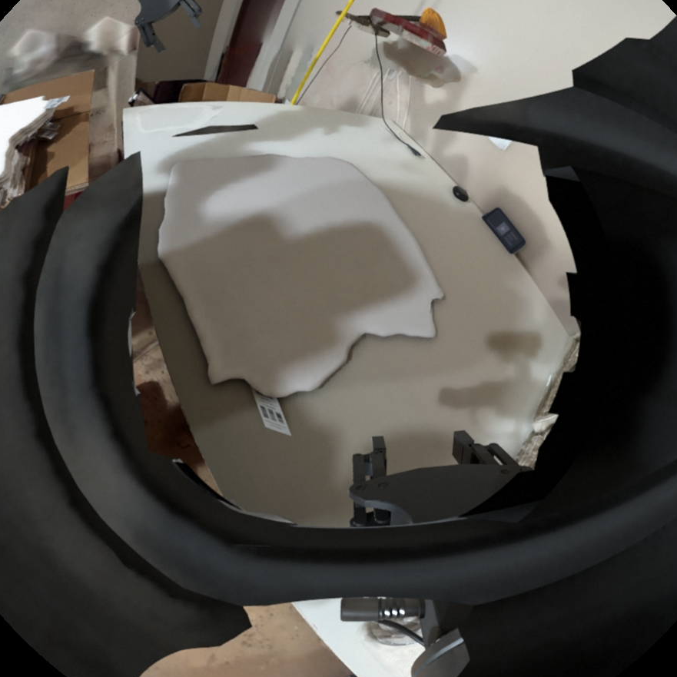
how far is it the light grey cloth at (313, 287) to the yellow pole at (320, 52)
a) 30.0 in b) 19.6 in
a
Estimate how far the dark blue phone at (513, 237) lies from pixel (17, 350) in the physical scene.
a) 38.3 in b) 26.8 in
a
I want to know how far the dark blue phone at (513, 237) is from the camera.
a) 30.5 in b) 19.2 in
a
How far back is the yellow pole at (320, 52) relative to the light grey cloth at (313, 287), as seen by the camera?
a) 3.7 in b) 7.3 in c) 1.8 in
b
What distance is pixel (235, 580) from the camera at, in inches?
0.5 in.
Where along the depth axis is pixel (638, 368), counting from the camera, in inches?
0.4 in.
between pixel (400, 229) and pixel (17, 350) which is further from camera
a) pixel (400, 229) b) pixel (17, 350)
a
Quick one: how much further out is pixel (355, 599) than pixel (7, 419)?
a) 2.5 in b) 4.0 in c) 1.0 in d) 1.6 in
a
